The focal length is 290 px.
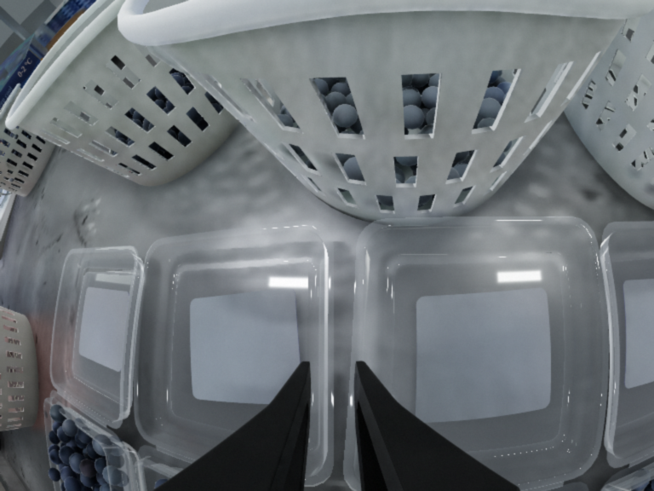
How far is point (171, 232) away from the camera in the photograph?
7.01 inches

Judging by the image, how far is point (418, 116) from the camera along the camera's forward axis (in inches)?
5.07

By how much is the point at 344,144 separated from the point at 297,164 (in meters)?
0.03

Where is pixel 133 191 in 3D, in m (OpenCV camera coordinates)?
(-0.161, -0.045, 0.204)

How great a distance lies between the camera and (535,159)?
132 millimetres

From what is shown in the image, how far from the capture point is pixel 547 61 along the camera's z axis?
3.5cm

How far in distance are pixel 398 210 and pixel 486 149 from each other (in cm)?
5.1

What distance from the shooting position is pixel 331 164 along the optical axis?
8.5 centimetres

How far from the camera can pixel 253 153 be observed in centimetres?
17.9

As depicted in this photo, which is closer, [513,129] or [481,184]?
[513,129]

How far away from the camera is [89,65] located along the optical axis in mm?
84

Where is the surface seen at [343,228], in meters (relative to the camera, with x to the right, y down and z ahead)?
(0.008, -0.009, 0.148)

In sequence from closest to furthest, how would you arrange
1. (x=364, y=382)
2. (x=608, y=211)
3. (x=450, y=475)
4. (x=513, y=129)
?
(x=450, y=475)
(x=513, y=129)
(x=364, y=382)
(x=608, y=211)

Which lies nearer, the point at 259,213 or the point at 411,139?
the point at 411,139

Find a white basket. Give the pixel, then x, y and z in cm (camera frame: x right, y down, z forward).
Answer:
(94, 49), at (-10.3, -8.7, 8.0)

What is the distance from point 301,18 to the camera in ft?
0.10

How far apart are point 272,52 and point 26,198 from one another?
1.900 ft

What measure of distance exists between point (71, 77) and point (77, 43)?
1.9cm
